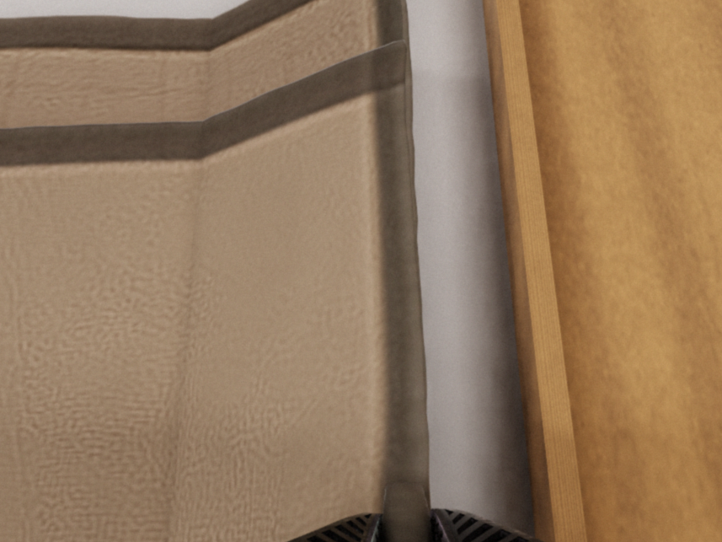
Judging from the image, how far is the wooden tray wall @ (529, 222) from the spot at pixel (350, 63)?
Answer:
~7.7 centimeters
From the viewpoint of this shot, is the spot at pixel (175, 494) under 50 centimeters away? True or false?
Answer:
true
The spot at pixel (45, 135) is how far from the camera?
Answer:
~25.2 centimeters
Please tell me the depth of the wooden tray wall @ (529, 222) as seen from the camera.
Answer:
~20.7 centimeters
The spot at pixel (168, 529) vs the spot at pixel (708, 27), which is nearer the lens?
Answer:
the spot at pixel (168, 529)
